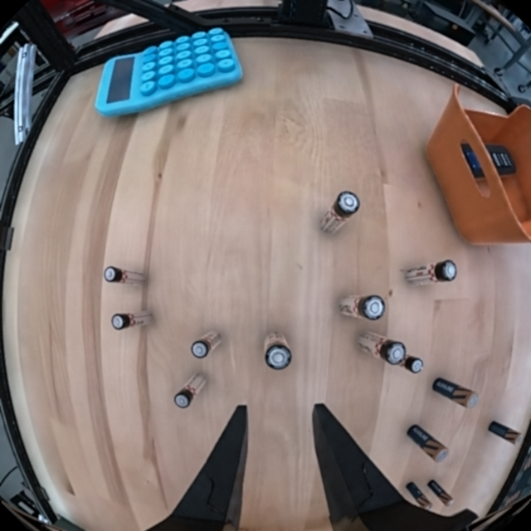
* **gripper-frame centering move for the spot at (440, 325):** 14.4 cm right and 1.9 cm down.
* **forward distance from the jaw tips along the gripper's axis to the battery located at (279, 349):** 3.4 cm.
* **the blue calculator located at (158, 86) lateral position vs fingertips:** 11.5 cm left.
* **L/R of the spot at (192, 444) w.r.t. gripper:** Left.
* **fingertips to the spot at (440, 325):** 16.3 cm.
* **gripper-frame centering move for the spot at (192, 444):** 6.9 cm left and 10.2 cm down.
